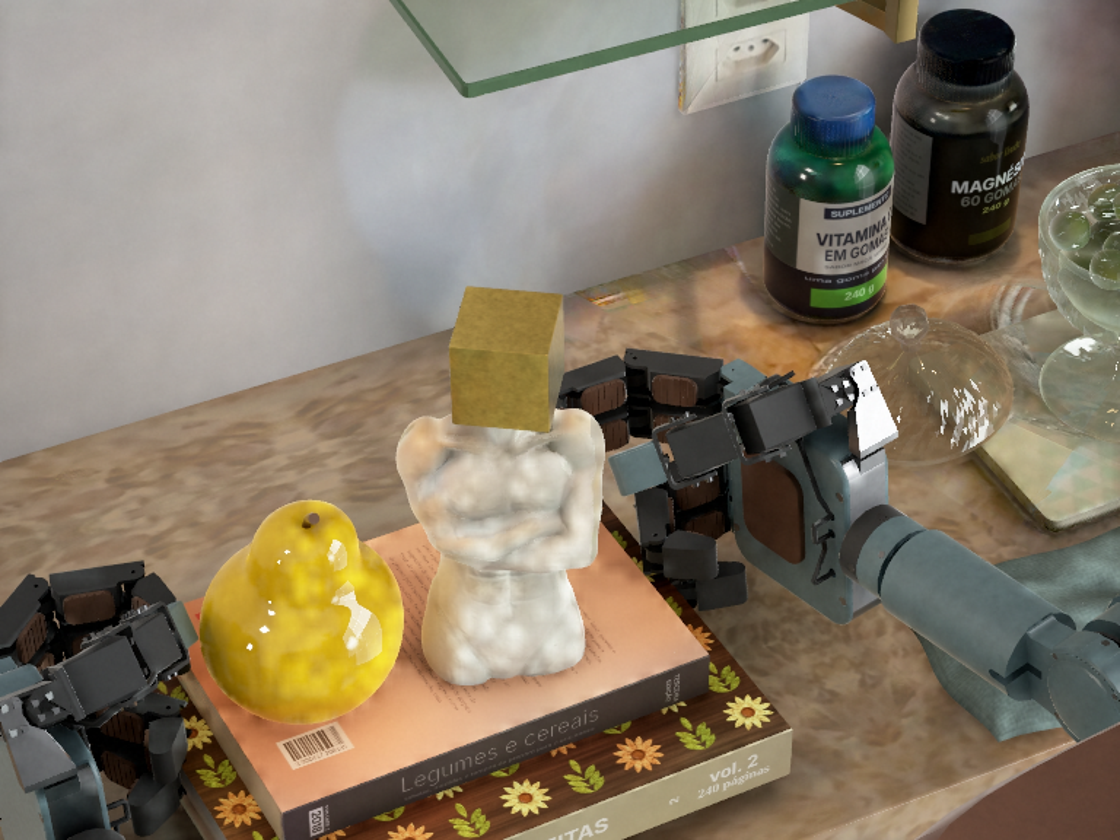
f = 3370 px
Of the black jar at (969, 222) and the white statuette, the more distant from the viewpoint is the black jar.
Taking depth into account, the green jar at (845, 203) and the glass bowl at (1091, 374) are 0.17 meters apart.
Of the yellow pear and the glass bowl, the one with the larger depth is the glass bowl.
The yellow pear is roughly 0.10 meters across.
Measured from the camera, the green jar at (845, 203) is 1.89 meters away.
